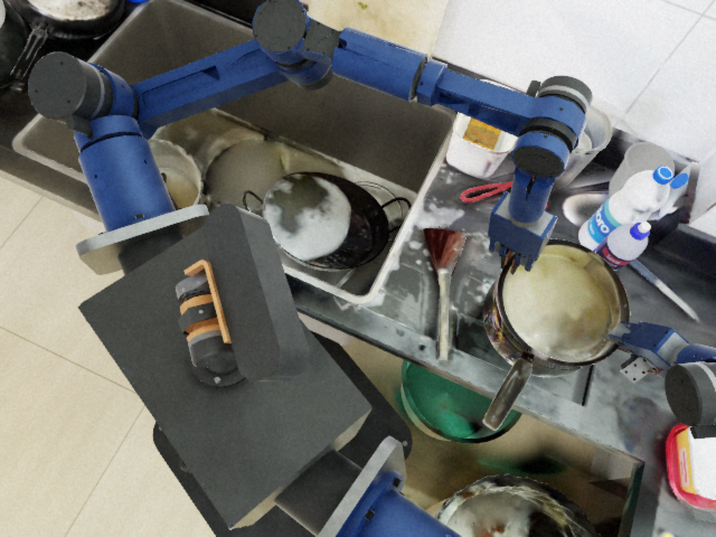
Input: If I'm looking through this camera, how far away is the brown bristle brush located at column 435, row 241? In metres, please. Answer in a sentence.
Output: It's roughly 1.08 m from the lens.
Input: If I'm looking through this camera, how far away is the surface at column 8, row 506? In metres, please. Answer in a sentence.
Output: It's roughly 1.63 m from the lens.
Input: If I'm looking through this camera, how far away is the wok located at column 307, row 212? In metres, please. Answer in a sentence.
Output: It's roughly 1.42 m from the lens.
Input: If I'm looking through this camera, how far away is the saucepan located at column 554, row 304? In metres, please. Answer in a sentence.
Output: It's roughly 0.95 m from the lens.
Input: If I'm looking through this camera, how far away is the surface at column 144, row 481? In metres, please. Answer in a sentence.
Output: It's roughly 1.68 m from the lens.
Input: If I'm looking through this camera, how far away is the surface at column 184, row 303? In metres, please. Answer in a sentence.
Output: It's roughly 0.48 m from the lens.
